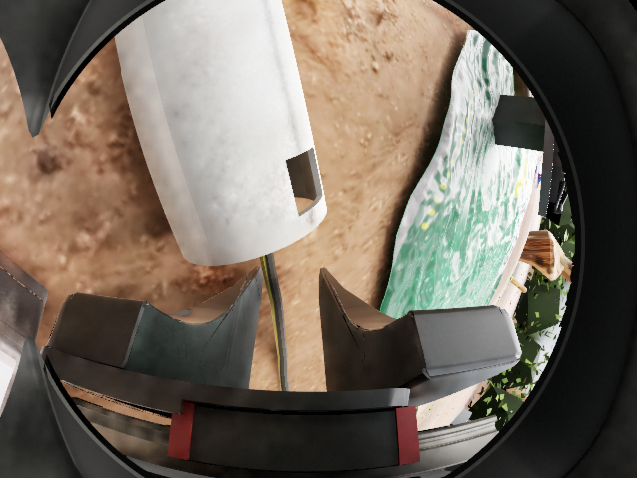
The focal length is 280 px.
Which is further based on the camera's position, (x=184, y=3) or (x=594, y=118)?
(x=184, y=3)

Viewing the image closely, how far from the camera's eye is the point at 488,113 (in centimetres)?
28.7

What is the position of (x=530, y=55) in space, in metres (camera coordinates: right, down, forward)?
(0.012, -0.011, 0.010)

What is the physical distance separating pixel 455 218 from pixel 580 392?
313 mm

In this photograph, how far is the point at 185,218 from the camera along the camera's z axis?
0.078 meters

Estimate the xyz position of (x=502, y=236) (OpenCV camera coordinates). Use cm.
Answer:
(34.0, -0.6, 44.3)

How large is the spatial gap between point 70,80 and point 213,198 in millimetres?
67

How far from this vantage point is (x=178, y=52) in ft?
0.179

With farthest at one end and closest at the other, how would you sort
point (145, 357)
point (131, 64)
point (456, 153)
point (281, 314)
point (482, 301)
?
point (482, 301) > point (456, 153) > point (281, 314) > point (131, 64) > point (145, 357)

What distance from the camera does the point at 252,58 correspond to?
0.207ft

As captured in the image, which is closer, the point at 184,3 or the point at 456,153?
the point at 184,3

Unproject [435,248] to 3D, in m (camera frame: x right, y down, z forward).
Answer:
(0.120, 0.009, 0.271)

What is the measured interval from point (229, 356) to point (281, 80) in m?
0.088

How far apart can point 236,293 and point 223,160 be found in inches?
2.07

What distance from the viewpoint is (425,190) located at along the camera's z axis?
0.732 feet

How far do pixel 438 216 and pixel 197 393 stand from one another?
26.0cm

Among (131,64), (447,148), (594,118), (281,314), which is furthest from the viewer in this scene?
(447,148)

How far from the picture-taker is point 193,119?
0.063 metres

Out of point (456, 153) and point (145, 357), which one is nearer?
point (145, 357)

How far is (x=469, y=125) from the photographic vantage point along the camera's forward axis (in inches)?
10.01

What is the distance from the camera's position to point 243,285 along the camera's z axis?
0.111m

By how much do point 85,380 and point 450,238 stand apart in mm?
325

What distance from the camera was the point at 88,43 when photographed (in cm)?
0.9
